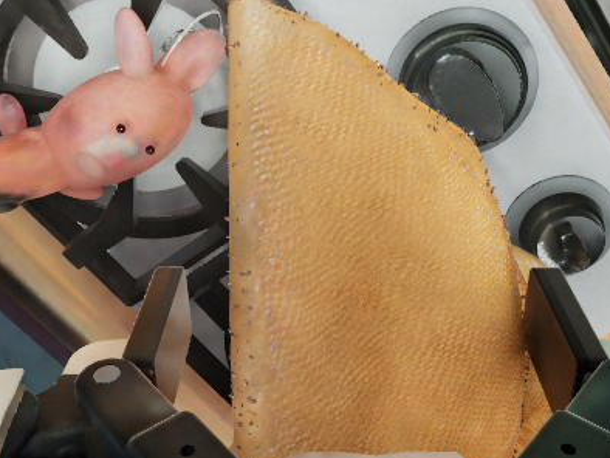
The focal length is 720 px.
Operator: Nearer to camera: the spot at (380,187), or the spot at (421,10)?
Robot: The spot at (380,187)
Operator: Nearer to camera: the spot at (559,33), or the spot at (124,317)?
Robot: The spot at (559,33)
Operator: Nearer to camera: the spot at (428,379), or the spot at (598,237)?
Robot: The spot at (428,379)
